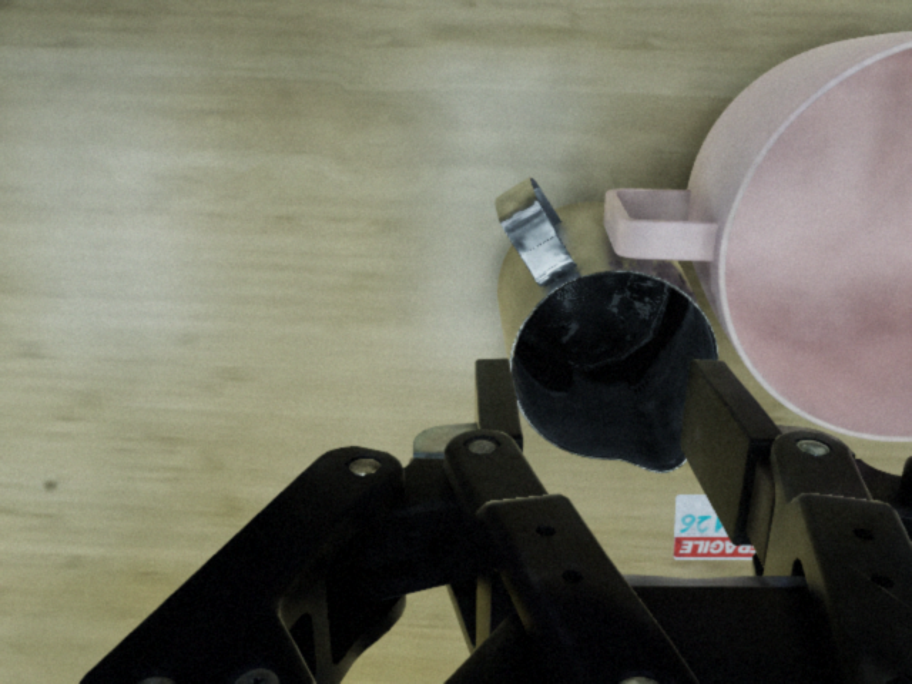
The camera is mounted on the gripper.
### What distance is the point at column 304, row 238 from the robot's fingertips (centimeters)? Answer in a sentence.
The gap from the gripper tips to the point at column 304, row 238 is around 19.5 centimeters.

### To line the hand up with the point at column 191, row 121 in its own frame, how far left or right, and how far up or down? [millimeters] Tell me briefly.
It's 138 millimeters left and 41 millimeters up.

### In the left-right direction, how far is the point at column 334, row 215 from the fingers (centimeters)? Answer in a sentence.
The lateral shift required before the jaws line up with the point at column 334, row 215 is 8.2 centimeters left.

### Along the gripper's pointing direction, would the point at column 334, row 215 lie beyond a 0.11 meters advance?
Yes.

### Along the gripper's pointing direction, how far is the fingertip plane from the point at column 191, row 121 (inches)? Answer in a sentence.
The remaining forward travel before the fingers are even with the point at column 191, row 121 is 6.8 inches.

